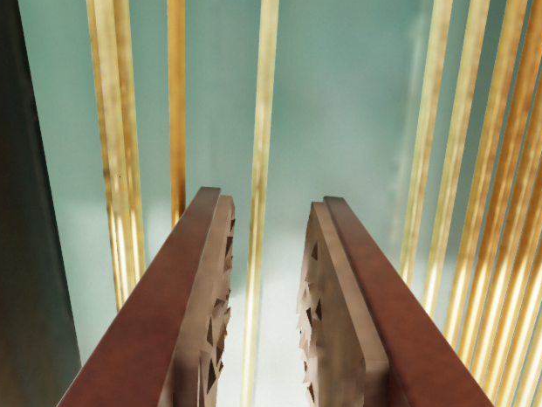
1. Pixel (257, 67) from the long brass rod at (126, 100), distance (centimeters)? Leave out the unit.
2.1
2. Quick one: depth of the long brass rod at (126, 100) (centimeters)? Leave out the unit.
6.3
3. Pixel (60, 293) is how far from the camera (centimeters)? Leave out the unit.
7.6
